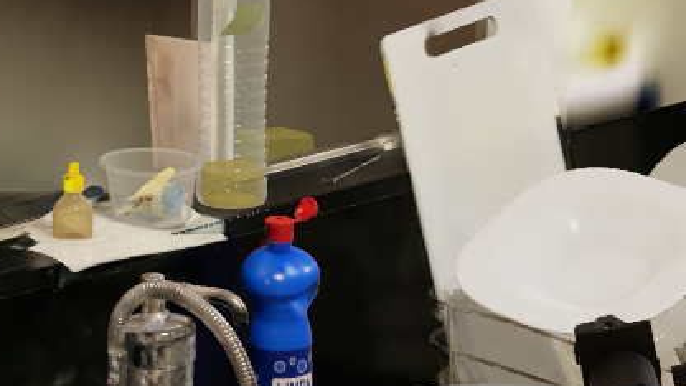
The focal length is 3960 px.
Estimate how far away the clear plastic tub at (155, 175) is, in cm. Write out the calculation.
Real size ≈ 8.3 cm
Edge pixels: (108, 188), (194, 188)
Size in the image = 194 - 108 = 86 px
Depth = focal length × real size / size in the image = 3960 × 8.3 / 86 = 382.2 cm
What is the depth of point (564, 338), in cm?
396.3
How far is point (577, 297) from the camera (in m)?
3.584
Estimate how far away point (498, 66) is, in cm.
418.0
